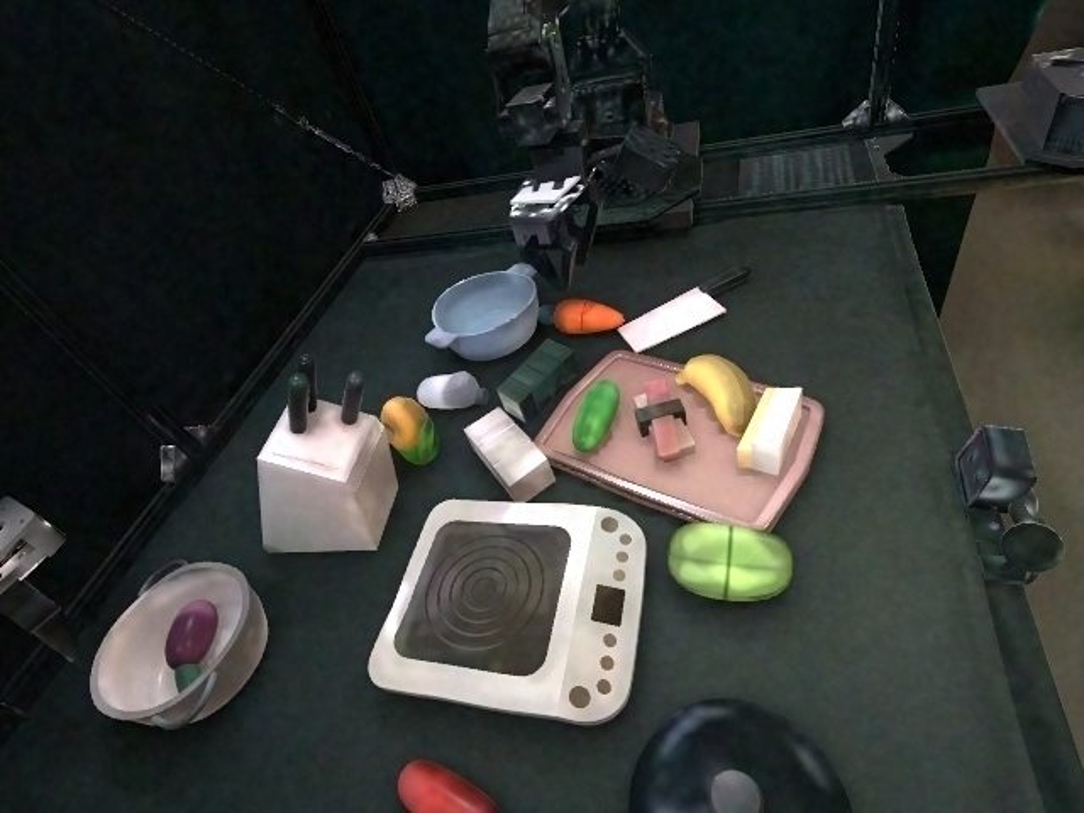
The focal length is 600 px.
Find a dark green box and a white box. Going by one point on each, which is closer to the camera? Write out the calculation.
Dark green box: at (539, 390), depth ≈ 58.9 cm
White box: at (514, 444), depth ≈ 53.4 cm
Depths: 53.4 < 58.9
Closer: white box
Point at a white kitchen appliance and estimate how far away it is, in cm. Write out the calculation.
Location: (473, 598)
Edge pixels: (401, 586), (640, 624)
Size in pixels = √((640 − 401)² + (624 − 586)²) = 242 px
Real size ≈ 18.0 cm
Depth = focal length × real size ÷ size in pixels = 600 × 18.0 ÷ 242 = 44.6 cm
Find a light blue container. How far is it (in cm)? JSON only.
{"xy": [483, 315], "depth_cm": 73.9}
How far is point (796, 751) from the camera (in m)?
0.338
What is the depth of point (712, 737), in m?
0.350
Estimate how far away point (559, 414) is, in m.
0.573
